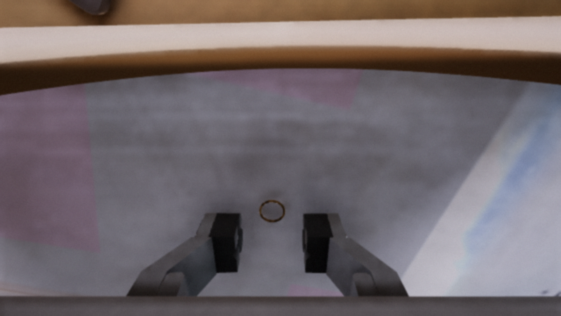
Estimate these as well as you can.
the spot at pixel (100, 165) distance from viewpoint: 118 mm
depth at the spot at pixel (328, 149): 113 mm
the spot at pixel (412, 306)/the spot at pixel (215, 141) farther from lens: the spot at pixel (215, 141)
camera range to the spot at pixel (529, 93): 102 mm
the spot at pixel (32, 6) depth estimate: 89 mm
